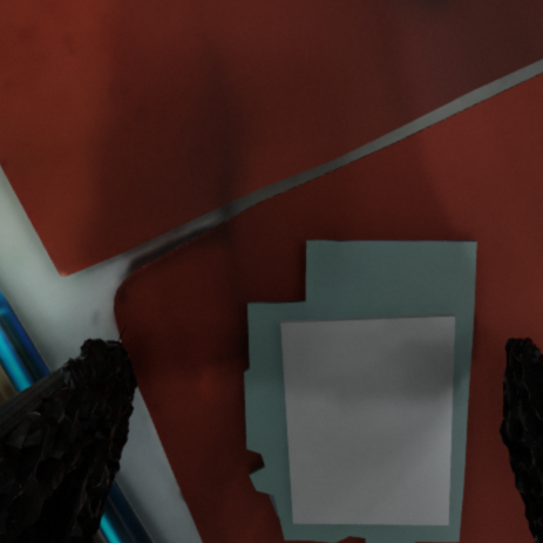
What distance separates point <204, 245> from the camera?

In this image, the depth of point <204, 245> is roughly 105 mm.

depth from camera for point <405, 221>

By my estimate, point <405, 221> is 102 mm from the camera.

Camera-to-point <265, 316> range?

Point <265, 316> has a depth from the camera of 107 mm.

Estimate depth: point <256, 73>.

Measured from the camera, point <256, 73> is 95 mm away.

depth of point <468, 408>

From the viewpoint of this photo, point <468, 408> is 112 mm away.

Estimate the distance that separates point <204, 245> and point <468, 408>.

The distance of point <204, 245> from point <468, 408> is about 65 mm.

